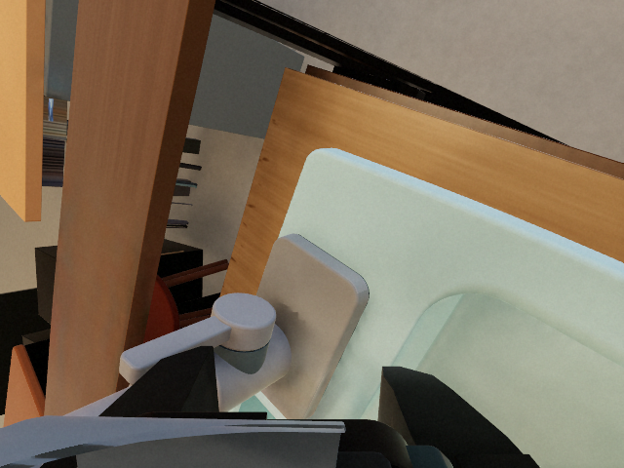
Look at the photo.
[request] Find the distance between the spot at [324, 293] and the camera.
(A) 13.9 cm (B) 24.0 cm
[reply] A
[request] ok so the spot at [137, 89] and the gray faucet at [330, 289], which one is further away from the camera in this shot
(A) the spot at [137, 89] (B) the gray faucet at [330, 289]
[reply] A
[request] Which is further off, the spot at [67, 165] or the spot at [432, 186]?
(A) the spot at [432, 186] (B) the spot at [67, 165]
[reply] B
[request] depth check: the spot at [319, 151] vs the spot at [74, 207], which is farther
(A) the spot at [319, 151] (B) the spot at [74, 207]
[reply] B
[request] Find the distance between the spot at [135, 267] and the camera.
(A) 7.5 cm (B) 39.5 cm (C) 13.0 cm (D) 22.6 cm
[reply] D
